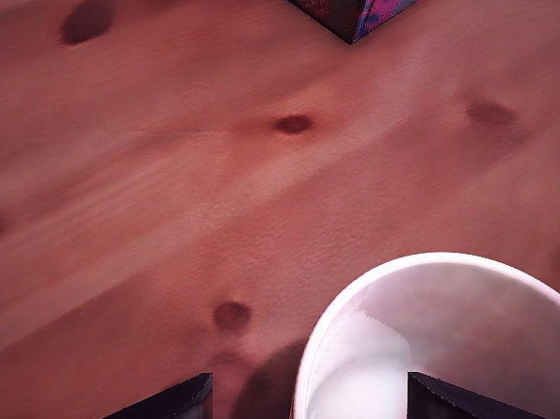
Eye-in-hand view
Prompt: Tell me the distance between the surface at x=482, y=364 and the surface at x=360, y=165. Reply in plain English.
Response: Around 112 mm, point to point.

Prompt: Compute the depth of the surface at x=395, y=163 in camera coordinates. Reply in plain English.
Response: It's roughly 242 mm from the lens.

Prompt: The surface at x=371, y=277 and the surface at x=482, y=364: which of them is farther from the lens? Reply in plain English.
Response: The surface at x=482, y=364 is more distant.

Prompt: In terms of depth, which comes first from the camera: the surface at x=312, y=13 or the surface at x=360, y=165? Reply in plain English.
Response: the surface at x=360, y=165

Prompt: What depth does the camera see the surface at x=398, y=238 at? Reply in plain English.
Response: Roughly 220 mm from the viewpoint.

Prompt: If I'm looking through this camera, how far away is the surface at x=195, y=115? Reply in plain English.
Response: The camera is 247 mm from the surface at x=195, y=115.

